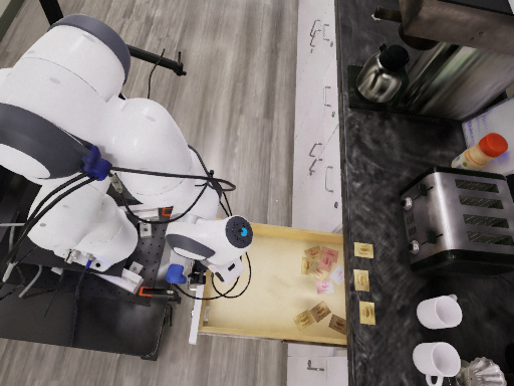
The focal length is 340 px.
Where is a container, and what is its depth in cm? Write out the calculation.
Location: (470, 162)
Edge pixels: (473, 146), (485, 163)
Size in the image = sqrt((485 - 473)^2 + (163 - 146)^2) = 21 px
True size: about 7.1 cm
Distance = focal length * true size / size in the image = 340 * 7.1 / 21 = 115.0 cm
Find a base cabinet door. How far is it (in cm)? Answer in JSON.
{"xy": [309, 4], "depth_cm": 222.2}
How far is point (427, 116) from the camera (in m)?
1.298
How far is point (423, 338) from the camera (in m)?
0.951
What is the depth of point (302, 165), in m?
1.804
